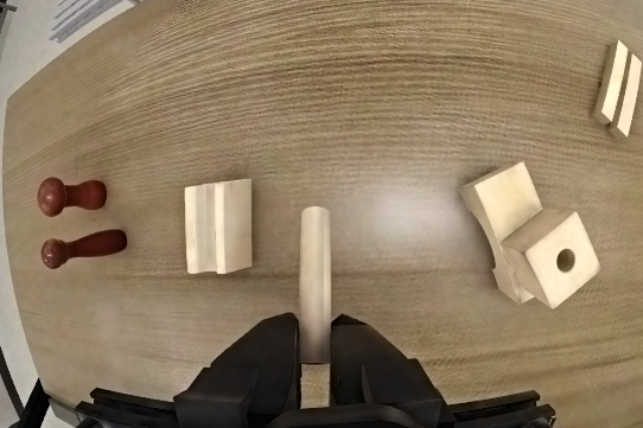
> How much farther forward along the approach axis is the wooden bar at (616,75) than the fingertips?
Approximately 1.6 inches.
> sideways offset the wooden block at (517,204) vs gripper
Maybe 3.7 inches to the right.
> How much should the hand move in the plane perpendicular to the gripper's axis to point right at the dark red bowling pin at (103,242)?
The move is 5.8 inches to the left and 0.9 inches up.
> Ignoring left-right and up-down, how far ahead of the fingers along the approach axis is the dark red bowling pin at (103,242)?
Looks like 3.6 inches.
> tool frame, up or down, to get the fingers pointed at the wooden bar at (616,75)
In the gripper frame, the vertical direction toward the wooden bar at (616,75) is up.
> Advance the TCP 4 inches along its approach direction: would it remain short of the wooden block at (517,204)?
nope
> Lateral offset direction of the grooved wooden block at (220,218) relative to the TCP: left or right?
Left, as far as I can tell.
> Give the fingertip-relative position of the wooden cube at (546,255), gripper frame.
I'd say 3.5 inches to the right, 1.0 inches up and 0.4 inches forward.
